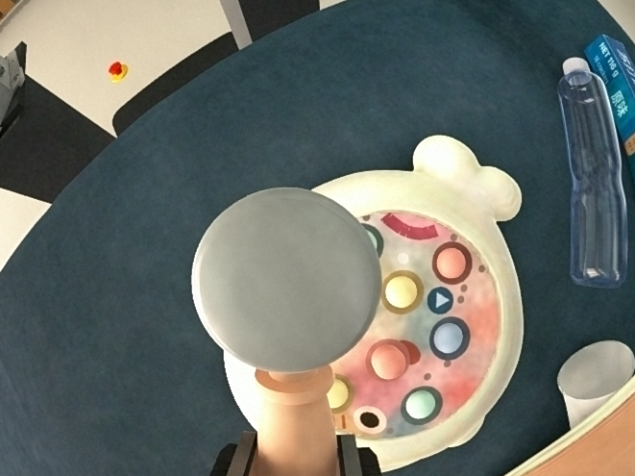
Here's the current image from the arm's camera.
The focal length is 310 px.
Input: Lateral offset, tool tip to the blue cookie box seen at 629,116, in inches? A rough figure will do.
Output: right by 14 in
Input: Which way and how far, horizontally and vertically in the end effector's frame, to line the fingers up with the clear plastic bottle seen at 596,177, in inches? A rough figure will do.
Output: right by 9 in, then up by 5 in
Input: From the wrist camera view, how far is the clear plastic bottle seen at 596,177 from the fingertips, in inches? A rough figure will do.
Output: 11 in
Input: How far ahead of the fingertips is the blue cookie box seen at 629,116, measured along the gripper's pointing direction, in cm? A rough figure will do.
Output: 13 cm
